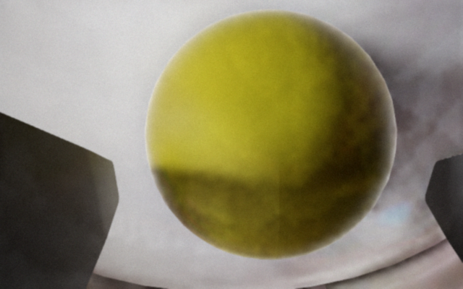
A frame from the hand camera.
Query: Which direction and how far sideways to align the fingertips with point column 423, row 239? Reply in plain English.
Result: Close to 65 millimetres right.
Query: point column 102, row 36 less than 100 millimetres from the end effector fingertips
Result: Yes
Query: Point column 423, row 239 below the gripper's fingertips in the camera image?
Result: Yes.
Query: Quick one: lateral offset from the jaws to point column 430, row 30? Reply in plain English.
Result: Best guess: 48 millimetres right.
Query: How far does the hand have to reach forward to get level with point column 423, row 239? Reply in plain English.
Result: About 42 millimetres.
